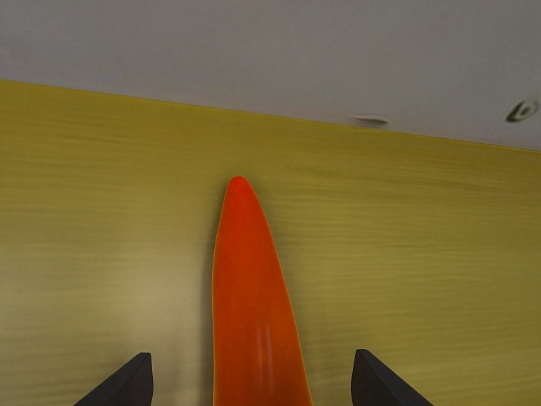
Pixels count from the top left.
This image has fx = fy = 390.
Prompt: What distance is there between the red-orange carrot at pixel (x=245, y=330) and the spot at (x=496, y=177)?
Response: ~8.1 inches

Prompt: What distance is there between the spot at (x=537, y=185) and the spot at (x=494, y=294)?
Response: ~3.8 inches

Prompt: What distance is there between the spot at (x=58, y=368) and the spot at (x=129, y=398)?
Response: ~2.6 inches

